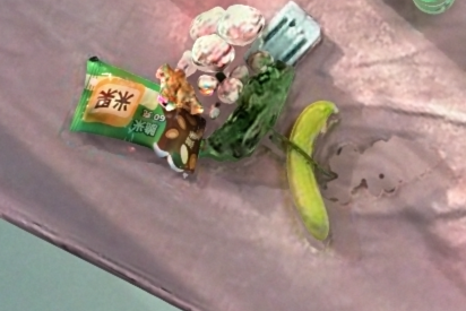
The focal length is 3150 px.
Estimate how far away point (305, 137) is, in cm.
431.9
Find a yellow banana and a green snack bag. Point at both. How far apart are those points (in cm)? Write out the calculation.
Yellow banana: at (299, 175), depth ≈ 431.0 cm
Green snack bag: at (147, 124), depth ≈ 432.8 cm
Gap across the image ≈ 22.0 cm
Depth gap = 432.8 - 431.0 = 1.8 cm
Total distance = √(gap across the image² + depth gap²) = √(22.0² + 1.8²) = 22.1 cm
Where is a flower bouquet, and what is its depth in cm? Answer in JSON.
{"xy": [261, 108], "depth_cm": 431.9}
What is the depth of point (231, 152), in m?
4.32
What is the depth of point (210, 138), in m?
4.33
